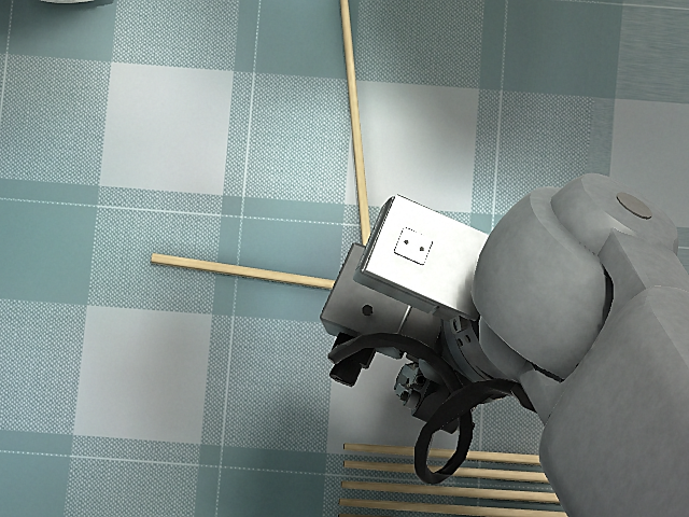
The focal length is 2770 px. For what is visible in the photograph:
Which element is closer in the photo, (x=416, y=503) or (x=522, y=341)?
(x=522, y=341)

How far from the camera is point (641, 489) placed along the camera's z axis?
1.140 m

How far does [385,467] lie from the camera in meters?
1.596

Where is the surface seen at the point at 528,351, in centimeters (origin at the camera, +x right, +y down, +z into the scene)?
(8.3, 4.2, 125.6)

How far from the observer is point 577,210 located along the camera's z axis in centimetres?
125.1

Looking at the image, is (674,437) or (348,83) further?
(348,83)

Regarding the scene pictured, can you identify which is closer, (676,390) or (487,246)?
(676,390)

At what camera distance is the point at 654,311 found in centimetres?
117.8

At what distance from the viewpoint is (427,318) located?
1.423 meters

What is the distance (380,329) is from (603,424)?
0.879ft

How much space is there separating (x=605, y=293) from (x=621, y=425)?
93mm

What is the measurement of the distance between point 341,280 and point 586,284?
0.226m

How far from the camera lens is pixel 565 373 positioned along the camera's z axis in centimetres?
125.8

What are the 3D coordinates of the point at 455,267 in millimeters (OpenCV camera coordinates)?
(53, 4, 1324)

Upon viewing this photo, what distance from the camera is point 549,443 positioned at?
120.7cm

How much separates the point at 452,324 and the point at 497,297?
8.1 centimetres

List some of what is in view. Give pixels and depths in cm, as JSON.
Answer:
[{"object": "wooden chopstick", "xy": [356, 142], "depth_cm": 164.6}]

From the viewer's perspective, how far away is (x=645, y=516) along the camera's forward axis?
1.133 m
